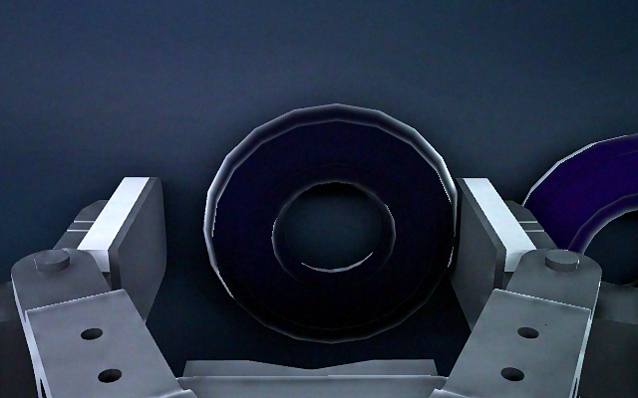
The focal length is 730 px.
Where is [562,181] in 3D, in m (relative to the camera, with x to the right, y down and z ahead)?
(0.049, -0.003, 0.146)

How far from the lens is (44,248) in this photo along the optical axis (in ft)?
0.526

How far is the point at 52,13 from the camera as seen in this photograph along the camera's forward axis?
141mm

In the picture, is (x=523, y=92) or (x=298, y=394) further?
(x=523, y=92)

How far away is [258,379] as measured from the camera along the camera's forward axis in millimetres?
87

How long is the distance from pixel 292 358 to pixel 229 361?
0.277ft

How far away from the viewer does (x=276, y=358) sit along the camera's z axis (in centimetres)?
17.4

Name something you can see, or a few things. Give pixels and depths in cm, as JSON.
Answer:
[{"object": "dark ring", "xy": [320, 140], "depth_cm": 13.7}]

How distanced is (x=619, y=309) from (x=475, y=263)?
30 mm

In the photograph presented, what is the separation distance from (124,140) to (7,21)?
0.031 m

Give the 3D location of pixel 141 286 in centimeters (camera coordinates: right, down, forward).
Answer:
(-3.3, 1.6, 13.5)

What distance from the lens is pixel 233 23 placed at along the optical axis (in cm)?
14.4

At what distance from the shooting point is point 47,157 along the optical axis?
152 mm

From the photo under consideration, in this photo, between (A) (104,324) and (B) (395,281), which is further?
(B) (395,281)

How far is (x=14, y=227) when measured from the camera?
0.519 ft

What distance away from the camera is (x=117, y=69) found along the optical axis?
0.146 m

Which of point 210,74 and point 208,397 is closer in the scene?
point 208,397

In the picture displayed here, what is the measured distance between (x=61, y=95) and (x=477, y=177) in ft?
0.289
